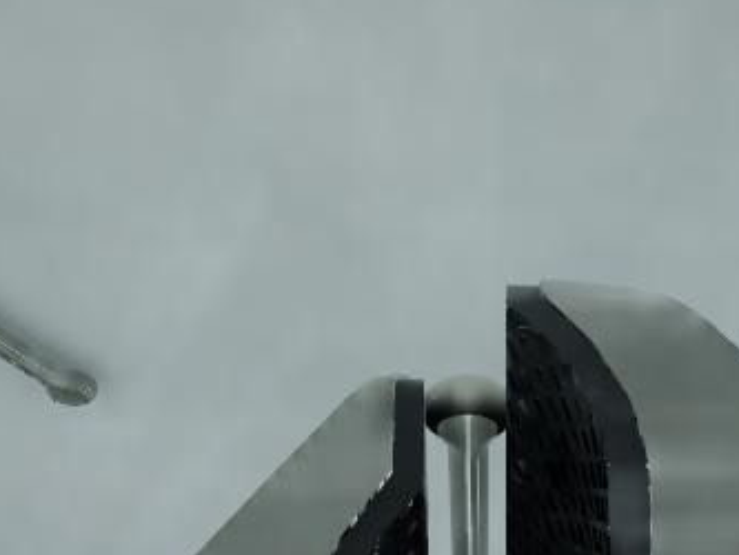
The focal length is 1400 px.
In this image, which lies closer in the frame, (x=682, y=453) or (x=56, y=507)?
(x=682, y=453)

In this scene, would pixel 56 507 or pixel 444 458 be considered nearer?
pixel 444 458

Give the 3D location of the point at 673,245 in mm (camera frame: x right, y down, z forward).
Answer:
(46, -5, 209)

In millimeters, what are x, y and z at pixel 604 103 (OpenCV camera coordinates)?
(31, -23, 182)

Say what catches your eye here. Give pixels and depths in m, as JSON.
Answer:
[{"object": "silver cotter pin", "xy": [467, 389], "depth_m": 0.124}]

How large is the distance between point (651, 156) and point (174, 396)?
0.338 feet

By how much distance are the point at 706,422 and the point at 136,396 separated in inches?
7.06

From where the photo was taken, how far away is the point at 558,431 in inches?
3.72

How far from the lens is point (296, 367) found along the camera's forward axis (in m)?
0.243

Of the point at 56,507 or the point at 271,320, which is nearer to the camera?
the point at 271,320

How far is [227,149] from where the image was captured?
0.634 ft

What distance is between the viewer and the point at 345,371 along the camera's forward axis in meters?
0.244

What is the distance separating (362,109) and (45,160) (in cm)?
4.5

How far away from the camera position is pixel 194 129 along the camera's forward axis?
190 mm

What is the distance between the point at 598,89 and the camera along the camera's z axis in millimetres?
180

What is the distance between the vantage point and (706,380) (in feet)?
0.289

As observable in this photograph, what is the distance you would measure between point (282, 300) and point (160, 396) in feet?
0.132

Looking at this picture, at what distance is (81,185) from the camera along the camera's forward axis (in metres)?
0.201
